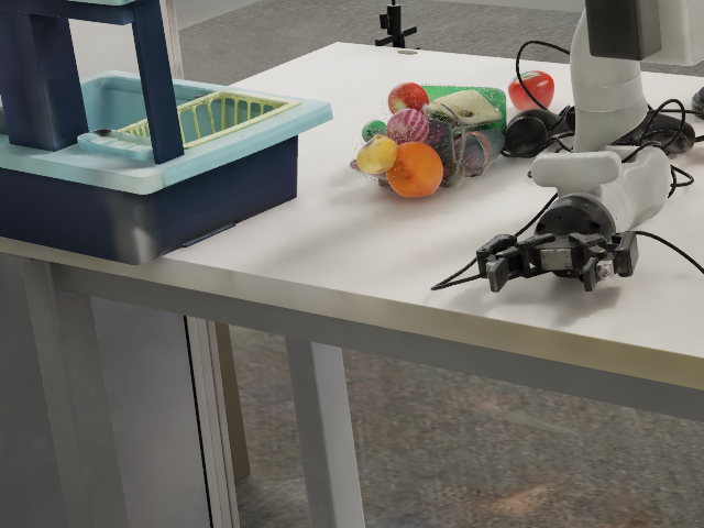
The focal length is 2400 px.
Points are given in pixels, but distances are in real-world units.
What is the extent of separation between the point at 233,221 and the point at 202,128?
0.651ft

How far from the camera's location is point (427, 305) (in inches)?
91.72

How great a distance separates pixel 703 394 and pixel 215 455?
50.70 inches

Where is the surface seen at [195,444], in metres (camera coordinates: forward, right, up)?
(3.399, -0.222, -0.257)

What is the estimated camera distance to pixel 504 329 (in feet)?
7.439

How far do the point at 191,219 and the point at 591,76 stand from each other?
18.41 inches

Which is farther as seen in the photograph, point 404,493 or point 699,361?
point 404,493

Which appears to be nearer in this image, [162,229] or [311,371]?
[162,229]

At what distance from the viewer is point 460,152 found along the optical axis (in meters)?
2.670

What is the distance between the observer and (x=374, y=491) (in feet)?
12.113

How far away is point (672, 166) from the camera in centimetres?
259.5

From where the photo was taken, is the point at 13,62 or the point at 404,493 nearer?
the point at 13,62

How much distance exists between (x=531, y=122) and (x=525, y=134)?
0.056ft

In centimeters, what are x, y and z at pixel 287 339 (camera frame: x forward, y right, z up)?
(324.3, -8.7, -10.2)

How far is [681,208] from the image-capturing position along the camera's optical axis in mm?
2507

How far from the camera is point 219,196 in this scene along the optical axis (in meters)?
2.615

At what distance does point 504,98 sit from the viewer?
9.156 feet
